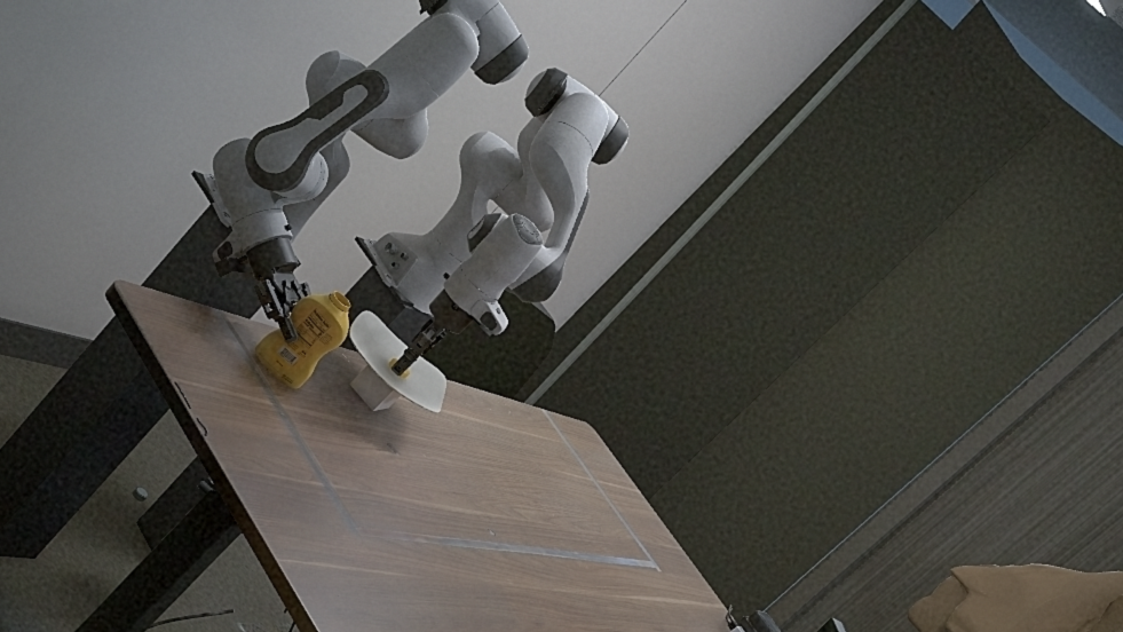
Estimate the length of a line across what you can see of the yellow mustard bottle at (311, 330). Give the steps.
True size ≈ 17.4 cm
Edge pixels: (271, 373), (345, 296)
Size in pixels = √((345 - 271)² + (373 - 296)²) = 107 px
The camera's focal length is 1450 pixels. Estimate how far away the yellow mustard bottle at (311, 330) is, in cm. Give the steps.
Depth = focal length × true size / size in pixels = 1450 × 17.4 / 107 = 235.8 cm
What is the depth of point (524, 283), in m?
2.558
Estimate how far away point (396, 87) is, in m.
2.307
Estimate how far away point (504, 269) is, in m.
2.459
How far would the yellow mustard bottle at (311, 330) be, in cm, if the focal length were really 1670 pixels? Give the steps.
Depth = focal length × true size / size in pixels = 1670 × 17.4 / 107 = 271.6 cm
